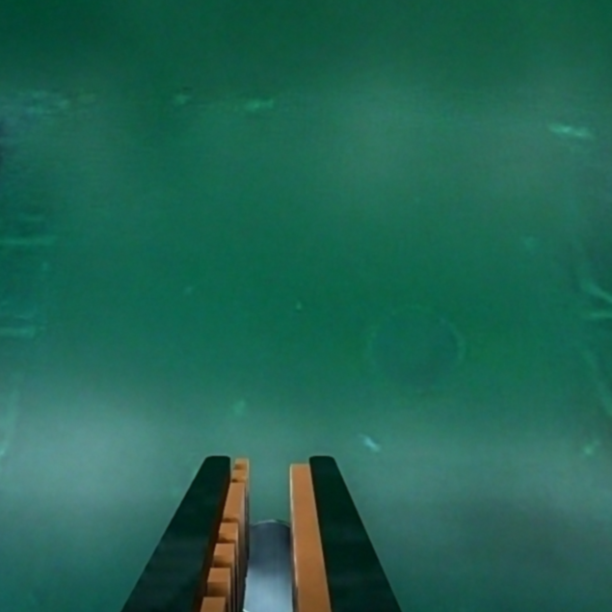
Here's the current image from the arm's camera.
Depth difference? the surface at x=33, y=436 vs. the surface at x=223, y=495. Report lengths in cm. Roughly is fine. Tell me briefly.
My estimate is 6 centimeters.
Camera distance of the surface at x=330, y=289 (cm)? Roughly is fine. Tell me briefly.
Roughly 14 centimeters from the viewpoint.
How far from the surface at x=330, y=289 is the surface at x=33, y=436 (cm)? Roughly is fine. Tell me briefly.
About 10 centimeters.
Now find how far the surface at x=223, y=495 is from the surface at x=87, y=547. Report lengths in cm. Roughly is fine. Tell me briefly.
Close to 8 centimeters.
